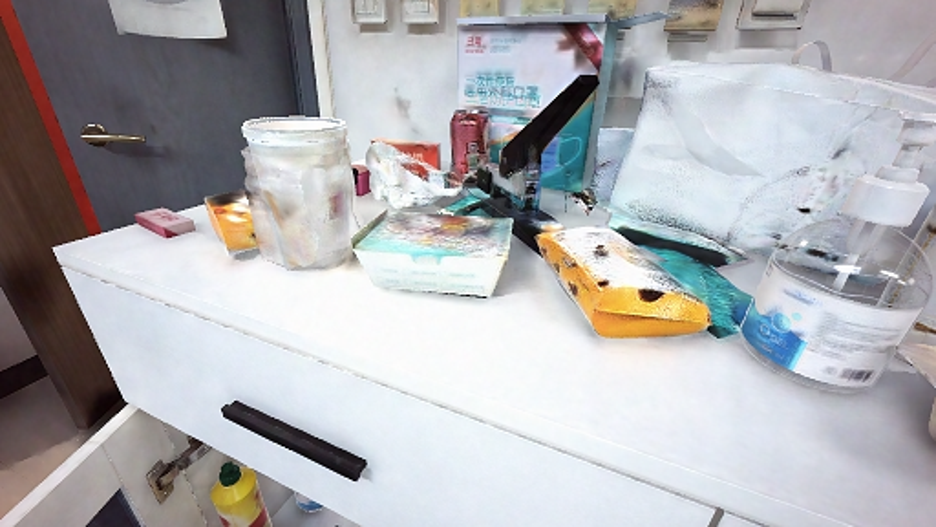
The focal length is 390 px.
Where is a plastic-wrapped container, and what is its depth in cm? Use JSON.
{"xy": [308, 158], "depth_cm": 31.1}
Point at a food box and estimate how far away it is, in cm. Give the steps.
Position in the image: (393, 264)
Endpoints: (351, 247), (507, 259)
Size in the image = sqrt((507 - 351)**2 + (259 - 247)**2) = 156 px
Real size ~ 13.2 cm
Distance from the camera = focal length * real size / size in the image = 390 * 13.2 / 156 = 33.0 cm
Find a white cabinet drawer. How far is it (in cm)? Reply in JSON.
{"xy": [180, 365], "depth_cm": 38.3}
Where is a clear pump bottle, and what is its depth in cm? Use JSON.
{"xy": [810, 301], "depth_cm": 23.6}
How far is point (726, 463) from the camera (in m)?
0.20
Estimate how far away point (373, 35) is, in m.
0.92
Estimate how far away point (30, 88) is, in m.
1.27
